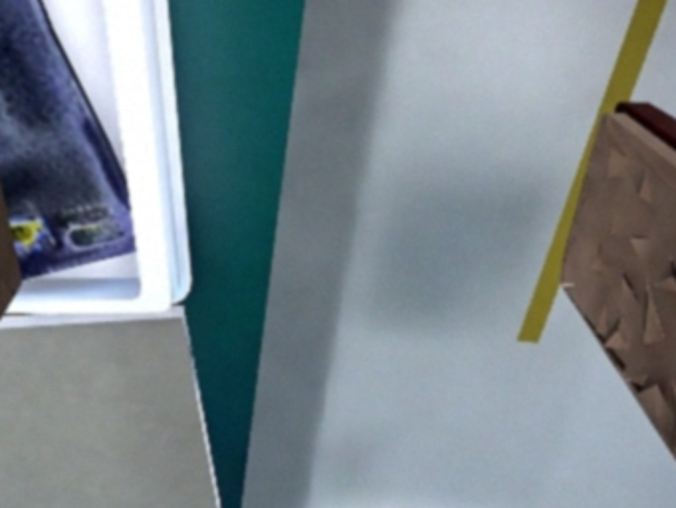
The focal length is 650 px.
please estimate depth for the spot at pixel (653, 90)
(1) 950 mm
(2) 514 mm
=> 1
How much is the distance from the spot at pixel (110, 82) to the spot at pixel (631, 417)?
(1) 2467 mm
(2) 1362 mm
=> 2
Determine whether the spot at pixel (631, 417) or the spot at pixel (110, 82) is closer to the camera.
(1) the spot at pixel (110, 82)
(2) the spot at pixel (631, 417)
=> 1
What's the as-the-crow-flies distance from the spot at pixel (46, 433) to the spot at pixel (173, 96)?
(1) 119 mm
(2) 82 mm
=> 1
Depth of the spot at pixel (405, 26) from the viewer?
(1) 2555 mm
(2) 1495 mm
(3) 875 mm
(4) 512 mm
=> 3
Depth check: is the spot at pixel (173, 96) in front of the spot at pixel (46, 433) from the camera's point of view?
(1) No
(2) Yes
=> 2
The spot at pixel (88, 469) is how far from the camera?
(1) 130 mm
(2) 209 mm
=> 2
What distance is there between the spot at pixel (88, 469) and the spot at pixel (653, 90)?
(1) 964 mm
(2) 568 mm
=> 1
